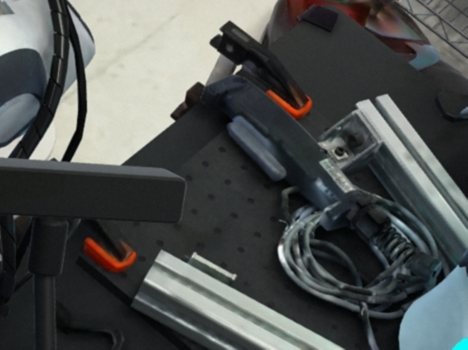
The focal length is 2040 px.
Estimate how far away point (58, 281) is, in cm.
163.5
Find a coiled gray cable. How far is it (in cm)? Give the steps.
Pixel: (344, 291)
Edges: (283, 234), (403, 313)
Size in pixels = sqrt((403 - 283)**2 + (313 - 234)**2) = 144 px
True size ~ 12.1 cm
Depth = focal length * true size / size in pixels = 2040 * 12.1 / 144 = 171.4 cm
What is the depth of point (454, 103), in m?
1.91
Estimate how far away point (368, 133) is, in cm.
178.8
